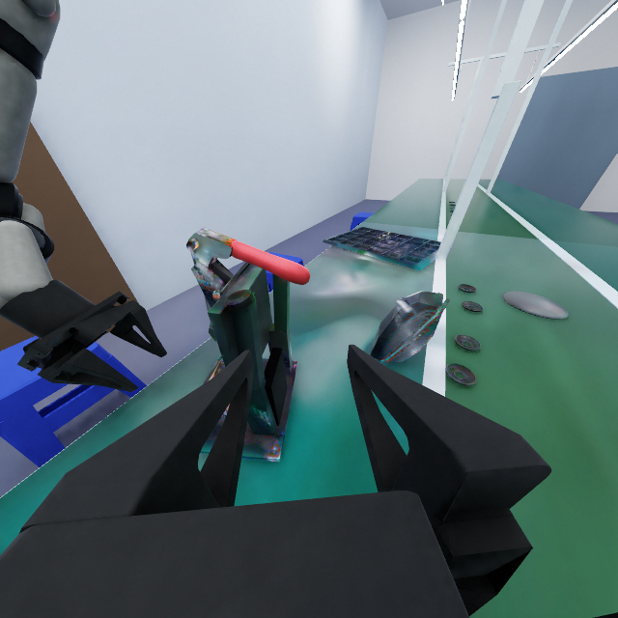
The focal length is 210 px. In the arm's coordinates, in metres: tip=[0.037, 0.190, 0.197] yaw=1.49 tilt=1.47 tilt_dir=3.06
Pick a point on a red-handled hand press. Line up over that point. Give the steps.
Red-handled hand press: pixel (271, 393)
Spot straight below the gripper: (307, 473)
Offset right in the image ≈ -0.033 m
Offset up in the image ≈ 0.048 m
Image right, in the arm's axes = (cos(yaw), sin(yaw)) = (cos(1.49), sin(1.49)) = (0.081, 0.997)
Image up, in the arm's axes = (-sin(yaw), cos(yaw)) = (-0.997, 0.081)
Move = offset right * image right + offset up * image up = -0.033 * (0.081, 0.997) + 0.048 * (-0.997, 0.081) = (-0.051, -0.029) m
New position = tip + move = (0.037, 0.190) + (-0.051, -0.029) = (-0.014, 0.161) m
Length of the move = sqrt((-0.051)^2 + (-0.029)^2) = 0.059 m
Lined up before moving (within 0.02 m)? 0.059 >= 0.02, so no
